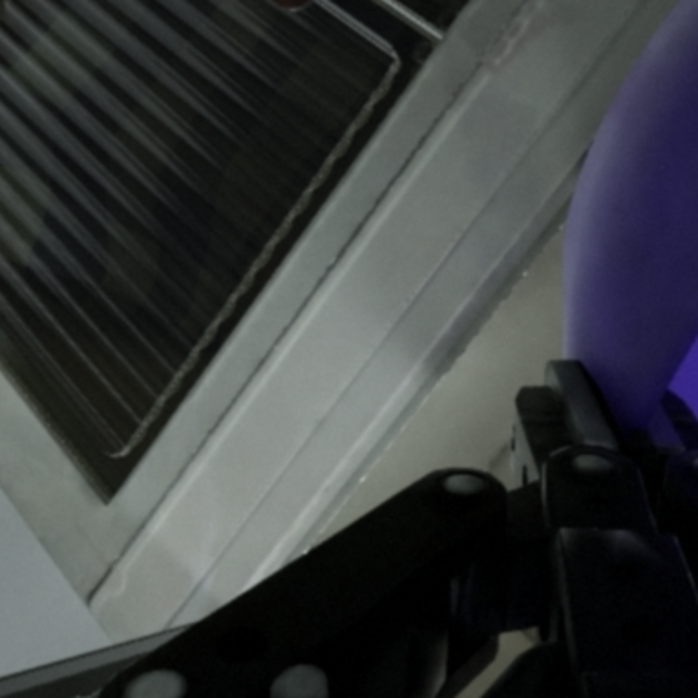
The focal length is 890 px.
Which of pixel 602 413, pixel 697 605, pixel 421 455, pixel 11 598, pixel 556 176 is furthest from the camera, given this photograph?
pixel 11 598

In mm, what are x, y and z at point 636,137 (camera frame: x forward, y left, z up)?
(152, -49, 36)

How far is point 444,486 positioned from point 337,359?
0.17m

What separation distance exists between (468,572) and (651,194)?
6.6 cm

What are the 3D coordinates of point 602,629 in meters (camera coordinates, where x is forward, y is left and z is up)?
(0.081, -0.023, -0.026)

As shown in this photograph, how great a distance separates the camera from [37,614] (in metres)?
0.73

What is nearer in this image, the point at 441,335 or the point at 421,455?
the point at 441,335

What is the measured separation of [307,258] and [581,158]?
92 millimetres

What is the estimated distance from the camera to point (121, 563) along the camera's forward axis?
1.025ft

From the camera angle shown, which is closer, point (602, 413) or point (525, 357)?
point (602, 413)

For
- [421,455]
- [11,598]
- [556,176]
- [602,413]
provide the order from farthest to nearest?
[11,598], [421,455], [556,176], [602,413]

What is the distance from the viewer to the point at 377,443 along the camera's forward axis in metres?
0.28

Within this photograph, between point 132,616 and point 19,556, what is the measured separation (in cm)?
49.0

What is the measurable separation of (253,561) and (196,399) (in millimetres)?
58

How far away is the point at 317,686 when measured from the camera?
0.08 metres

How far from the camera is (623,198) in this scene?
0.487 ft

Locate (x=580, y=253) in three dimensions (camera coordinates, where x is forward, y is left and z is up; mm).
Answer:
(169, -44, 18)

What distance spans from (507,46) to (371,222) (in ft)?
0.22

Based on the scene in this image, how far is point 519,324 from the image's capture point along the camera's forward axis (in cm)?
42.2

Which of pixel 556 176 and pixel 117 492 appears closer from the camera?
pixel 556 176

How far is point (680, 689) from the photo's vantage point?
0.233 feet

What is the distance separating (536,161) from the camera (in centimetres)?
25.5

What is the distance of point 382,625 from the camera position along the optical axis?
0.314ft
